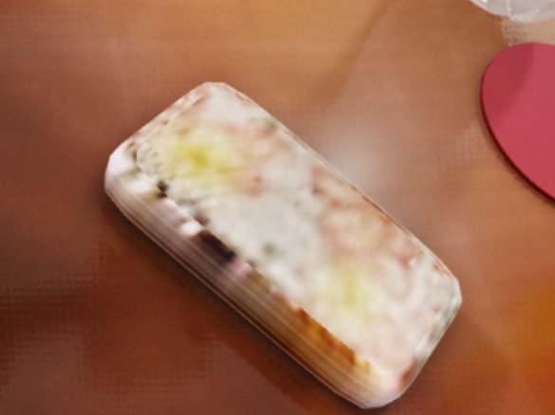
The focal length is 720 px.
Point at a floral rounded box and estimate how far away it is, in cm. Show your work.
Location: (340, 260)
Edge pixels: (148, 123), (427, 359)
Apparent size = √((427 − 148)² + (359 − 123)²) = 365 px
Actual size ≈ 10.2 cm
Distance from the camera = focal length × actual size / apparent size = 720 × 10.2 / 365 = 20.1 cm
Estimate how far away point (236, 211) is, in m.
0.198
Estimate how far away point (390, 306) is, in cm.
19.9
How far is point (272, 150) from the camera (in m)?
0.212
